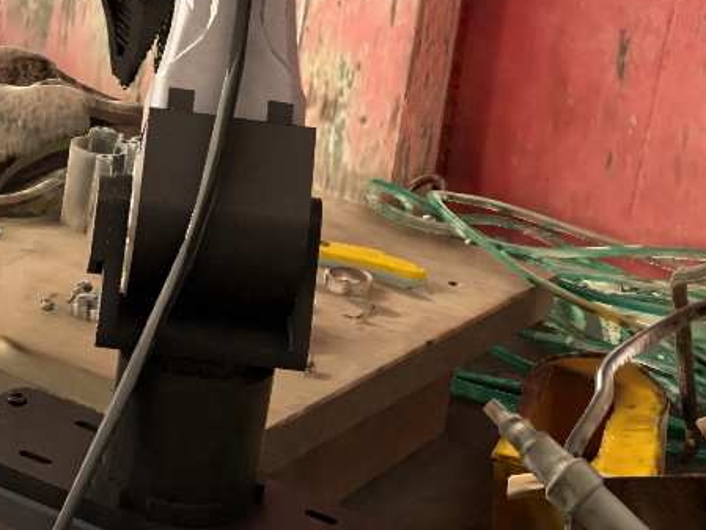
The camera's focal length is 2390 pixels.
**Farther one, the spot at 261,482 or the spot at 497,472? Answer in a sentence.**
That's the spot at 497,472.

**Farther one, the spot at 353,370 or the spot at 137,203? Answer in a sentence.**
That's the spot at 353,370.

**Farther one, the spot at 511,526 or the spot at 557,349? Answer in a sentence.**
That's the spot at 557,349.

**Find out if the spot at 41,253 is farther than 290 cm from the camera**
no

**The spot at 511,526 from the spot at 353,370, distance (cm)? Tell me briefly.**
Approximately 13 cm.

